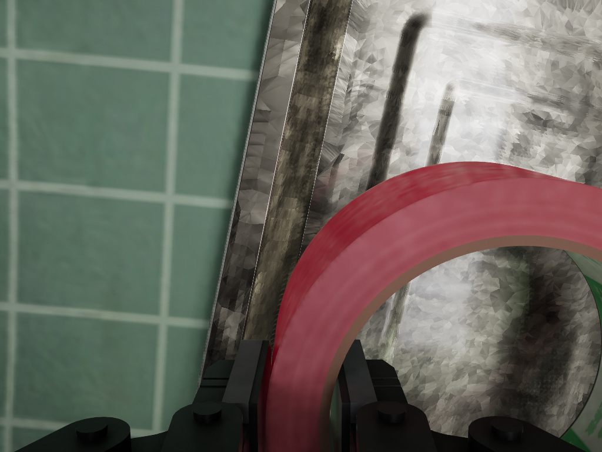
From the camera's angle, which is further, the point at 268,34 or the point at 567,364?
the point at 567,364

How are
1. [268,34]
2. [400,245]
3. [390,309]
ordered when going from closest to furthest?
[400,245] → [268,34] → [390,309]

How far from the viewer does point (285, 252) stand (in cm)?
19.2

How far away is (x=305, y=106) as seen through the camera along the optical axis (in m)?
0.180

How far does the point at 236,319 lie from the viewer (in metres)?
0.184

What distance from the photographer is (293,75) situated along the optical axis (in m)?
0.172

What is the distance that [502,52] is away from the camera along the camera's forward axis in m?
0.186

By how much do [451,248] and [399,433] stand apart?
0.125ft

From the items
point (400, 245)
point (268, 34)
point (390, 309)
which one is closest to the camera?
point (400, 245)

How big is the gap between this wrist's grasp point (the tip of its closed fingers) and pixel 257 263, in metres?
0.045

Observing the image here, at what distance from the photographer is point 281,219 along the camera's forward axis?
18.5cm

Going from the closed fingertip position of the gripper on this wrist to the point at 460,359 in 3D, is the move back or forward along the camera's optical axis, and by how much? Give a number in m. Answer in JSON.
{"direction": "forward", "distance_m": 0.054}

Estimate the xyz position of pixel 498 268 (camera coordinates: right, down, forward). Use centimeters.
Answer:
(6.1, 1.3, 19.8)

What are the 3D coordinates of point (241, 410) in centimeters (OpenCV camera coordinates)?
(-1.1, 3.4, 11.8)

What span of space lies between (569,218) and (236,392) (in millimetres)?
72

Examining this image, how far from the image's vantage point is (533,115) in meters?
0.189

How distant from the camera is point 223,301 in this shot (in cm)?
18.3

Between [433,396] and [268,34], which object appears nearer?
[268,34]

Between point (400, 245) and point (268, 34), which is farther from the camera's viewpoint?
point (268, 34)

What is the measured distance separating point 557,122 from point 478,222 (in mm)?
84

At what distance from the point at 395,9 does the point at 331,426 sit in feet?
0.381

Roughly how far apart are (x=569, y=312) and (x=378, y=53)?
0.326ft

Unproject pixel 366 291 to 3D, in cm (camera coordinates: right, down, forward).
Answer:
(1.3, 1.3, 12.6)

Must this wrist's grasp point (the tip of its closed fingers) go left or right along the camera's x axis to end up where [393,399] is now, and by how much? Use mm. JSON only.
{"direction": "right", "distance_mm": 18}

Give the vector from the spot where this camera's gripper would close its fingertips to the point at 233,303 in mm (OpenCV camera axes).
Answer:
(-19, -16, 35)

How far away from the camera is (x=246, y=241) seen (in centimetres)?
18.0

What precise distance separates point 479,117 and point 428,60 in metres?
0.023
